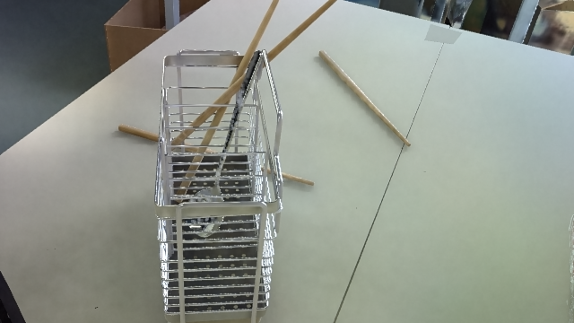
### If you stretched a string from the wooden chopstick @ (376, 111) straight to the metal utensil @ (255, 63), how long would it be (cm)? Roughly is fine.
Best guess: 31cm.

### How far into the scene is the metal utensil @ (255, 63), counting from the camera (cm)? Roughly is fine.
Roughly 45cm.

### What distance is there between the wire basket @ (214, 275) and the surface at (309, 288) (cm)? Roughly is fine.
About 9cm apart.

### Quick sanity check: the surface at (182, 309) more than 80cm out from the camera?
No.

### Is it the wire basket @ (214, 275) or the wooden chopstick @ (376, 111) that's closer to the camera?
The wire basket sits closer.

